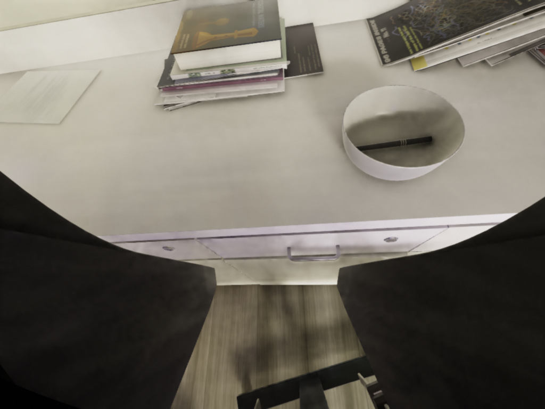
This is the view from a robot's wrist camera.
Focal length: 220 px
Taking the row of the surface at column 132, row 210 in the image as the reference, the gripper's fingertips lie below it.
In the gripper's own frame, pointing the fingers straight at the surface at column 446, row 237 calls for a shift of 329 mm to the right and 143 mm down.
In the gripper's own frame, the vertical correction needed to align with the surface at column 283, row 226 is 95 mm down.
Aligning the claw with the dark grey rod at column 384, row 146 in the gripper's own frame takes 185 mm to the right and 24 mm up.
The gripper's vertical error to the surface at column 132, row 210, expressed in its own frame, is 90 mm down.
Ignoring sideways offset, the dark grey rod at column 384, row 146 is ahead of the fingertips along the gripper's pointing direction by 288 mm.
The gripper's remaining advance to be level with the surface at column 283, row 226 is 226 mm.
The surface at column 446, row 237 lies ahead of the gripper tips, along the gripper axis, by 270 mm.
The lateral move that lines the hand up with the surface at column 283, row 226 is 16 mm to the right.
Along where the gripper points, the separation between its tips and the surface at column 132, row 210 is 278 mm.
